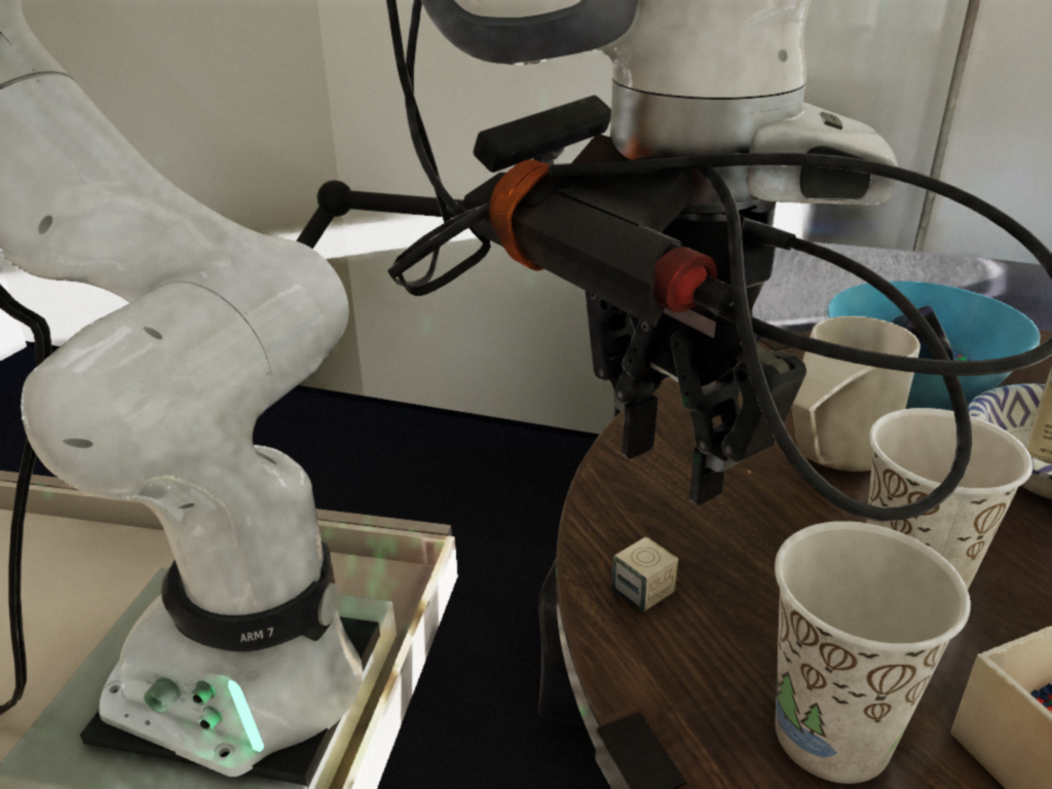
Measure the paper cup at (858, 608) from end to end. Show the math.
True size: about 13.1 cm
Edge pixels: (782, 747), (901, 533)
Apparent size = sqrt((901 - 782)^2 + (747 - 533)^2) = 245 px
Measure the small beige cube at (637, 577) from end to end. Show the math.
True size: about 4.6 cm
Edge pixels: (615, 592), (672, 554)
Apparent size = sqrt((672 - 615)^2 + (592 - 554)^2) = 69 px
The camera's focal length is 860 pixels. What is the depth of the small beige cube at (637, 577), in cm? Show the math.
Depth = focal length * true size / apparent size = 860 * 4.6 / 69 = 57.3 cm
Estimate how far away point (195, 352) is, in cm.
53.1
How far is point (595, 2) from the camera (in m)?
0.352
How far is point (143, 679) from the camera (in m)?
0.720
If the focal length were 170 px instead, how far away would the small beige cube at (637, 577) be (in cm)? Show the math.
Depth = focal length * true size / apparent size = 170 * 4.6 / 69 = 11.3 cm
